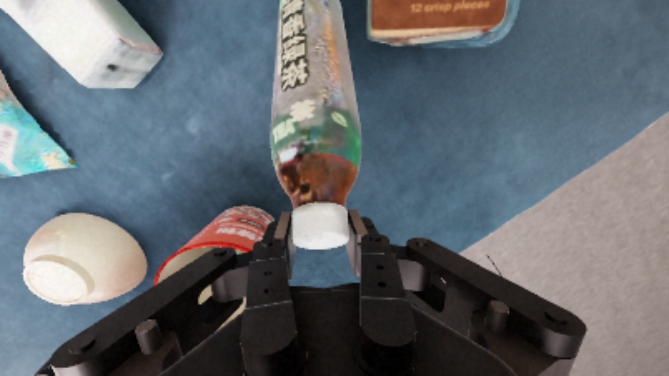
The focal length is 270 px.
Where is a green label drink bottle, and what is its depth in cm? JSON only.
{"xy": [310, 50], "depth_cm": 16.2}
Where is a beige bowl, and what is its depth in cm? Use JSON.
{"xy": [97, 250], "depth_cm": 29.3}
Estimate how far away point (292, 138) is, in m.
0.141
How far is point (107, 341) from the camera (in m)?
0.067
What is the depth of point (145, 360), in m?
0.070
